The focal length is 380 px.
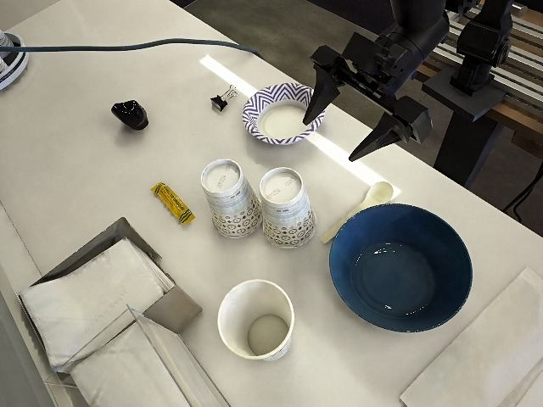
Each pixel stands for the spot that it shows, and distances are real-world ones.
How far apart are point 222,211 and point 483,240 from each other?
383 millimetres

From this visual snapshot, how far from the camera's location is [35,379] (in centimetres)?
42.7

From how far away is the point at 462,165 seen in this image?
103.8 cm

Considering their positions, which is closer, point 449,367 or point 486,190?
point 449,367

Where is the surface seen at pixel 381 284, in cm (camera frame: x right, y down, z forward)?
(15.5, 11.5, 54.0)

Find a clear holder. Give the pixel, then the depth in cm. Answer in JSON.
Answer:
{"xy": [181, 370], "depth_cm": 42.5}

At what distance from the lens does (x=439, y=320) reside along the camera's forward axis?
451mm

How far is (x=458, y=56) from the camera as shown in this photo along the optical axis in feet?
2.888

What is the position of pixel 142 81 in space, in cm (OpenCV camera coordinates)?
(-28.9, -27.2, 85.4)

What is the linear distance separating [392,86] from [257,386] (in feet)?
1.392

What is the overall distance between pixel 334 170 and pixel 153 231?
326mm

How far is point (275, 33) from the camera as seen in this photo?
2.259m

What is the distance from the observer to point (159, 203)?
26.54 inches

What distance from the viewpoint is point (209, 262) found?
0.601m

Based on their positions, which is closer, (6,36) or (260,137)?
(260,137)

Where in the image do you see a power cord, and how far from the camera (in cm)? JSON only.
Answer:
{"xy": [224, 43], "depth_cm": 80.9}

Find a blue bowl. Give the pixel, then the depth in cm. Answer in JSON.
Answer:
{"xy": [395, 267], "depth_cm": 54.9}

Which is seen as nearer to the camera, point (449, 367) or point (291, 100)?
point (449, 367)

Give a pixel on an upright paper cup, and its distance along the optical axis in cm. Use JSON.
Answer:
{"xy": [255, 331], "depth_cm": 52.5}

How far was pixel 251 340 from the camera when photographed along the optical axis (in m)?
0.520

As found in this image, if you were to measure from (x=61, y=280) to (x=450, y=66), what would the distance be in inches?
35.02
